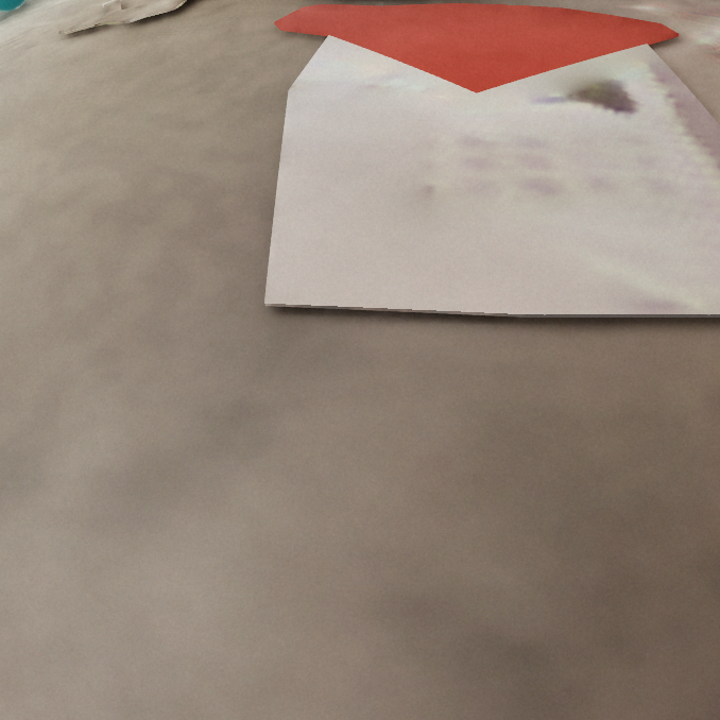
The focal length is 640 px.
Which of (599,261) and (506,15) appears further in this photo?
(506,15)

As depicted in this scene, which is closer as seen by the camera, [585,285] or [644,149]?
[585,285]

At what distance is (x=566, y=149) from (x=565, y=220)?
0.112 ft

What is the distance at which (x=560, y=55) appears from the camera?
0.692 feet

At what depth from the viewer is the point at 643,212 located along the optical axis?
0.474 feet

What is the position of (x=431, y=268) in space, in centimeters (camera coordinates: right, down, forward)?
(1.6, -2.1, 14.2)

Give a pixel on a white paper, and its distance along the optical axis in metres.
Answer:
(693, 239), 0.135 metres

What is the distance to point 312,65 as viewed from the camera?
23.5 cm

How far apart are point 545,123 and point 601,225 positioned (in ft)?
0.17

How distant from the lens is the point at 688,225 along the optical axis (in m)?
0.14

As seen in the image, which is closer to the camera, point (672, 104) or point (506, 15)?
point (672, 104)

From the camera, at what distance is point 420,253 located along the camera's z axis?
0.15m

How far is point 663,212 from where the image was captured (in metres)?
0.14

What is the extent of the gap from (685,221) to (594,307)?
4.0 centimetres

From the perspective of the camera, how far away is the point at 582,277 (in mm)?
133

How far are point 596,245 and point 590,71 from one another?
99 millimetres

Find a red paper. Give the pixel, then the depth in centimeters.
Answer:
(492, 46), 22.4 centimeters

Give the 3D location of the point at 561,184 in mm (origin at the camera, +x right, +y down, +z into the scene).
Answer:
(53, -45, 157)

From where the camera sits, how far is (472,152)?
17.3 cm

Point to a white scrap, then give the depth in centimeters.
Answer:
(118, 18), 35.8 centimeters
